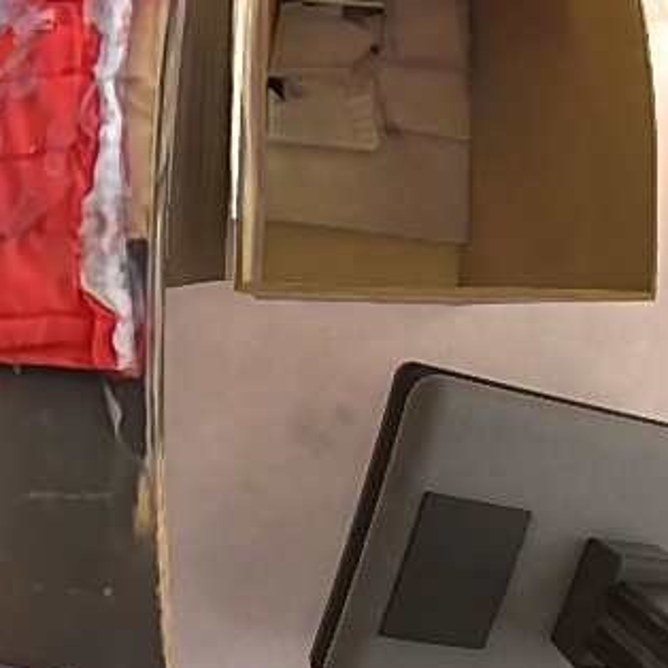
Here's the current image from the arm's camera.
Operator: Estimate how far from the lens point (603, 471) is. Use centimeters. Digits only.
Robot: 76.5
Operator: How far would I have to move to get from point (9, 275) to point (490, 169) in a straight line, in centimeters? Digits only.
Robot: 70.6
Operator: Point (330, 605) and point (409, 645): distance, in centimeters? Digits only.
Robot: 14.0
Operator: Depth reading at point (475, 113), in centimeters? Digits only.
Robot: 84.6
